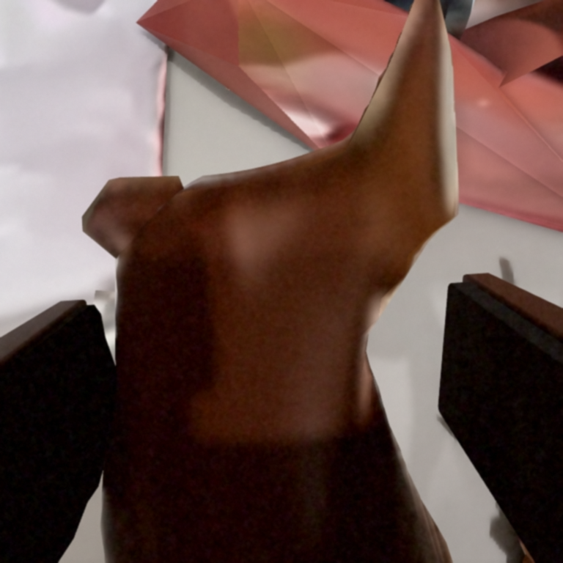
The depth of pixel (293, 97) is 0.193 meters.
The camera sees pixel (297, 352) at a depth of 0.051 meters.
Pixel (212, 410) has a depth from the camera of 0.050 meters.
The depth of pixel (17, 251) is 0.193 meters.
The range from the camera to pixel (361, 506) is 0.046 meters.
